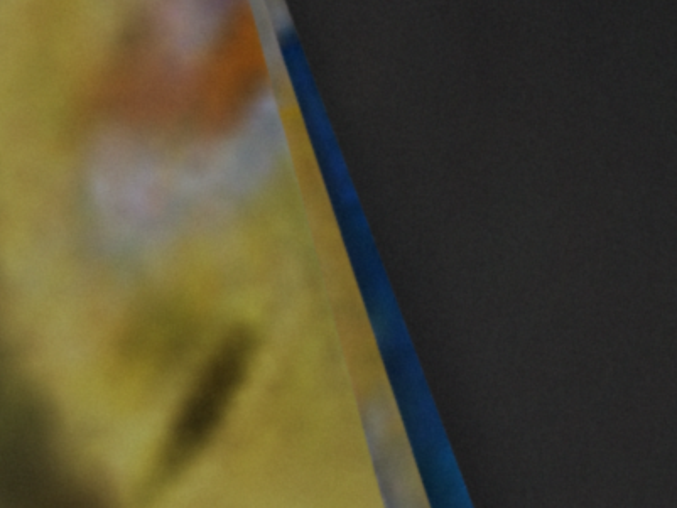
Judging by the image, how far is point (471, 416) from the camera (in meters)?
1.15

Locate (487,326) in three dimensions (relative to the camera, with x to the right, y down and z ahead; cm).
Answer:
(4.5, 2.2, 115.4)

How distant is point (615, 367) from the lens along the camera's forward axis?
3.858 ft

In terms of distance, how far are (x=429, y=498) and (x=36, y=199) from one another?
0.604ft

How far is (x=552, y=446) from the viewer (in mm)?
1158

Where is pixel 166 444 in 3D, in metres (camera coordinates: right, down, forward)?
(-0.043, 0.048, 0.956)

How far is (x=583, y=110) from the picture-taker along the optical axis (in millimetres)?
1188

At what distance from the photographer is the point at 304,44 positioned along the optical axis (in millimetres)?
1138

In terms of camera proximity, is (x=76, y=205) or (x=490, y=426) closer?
(x=76, y=205)

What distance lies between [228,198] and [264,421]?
0.192ft

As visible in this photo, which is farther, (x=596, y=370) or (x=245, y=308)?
(x=596, y=370)

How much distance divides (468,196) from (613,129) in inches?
2.42

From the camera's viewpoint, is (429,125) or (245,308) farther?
(429,125)

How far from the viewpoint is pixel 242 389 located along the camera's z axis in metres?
0.97

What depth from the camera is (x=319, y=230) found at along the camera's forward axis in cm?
103.9

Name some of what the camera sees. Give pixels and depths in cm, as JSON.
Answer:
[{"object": "book", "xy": [37, 313], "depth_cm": 94.4}]

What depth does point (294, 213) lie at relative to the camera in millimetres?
989
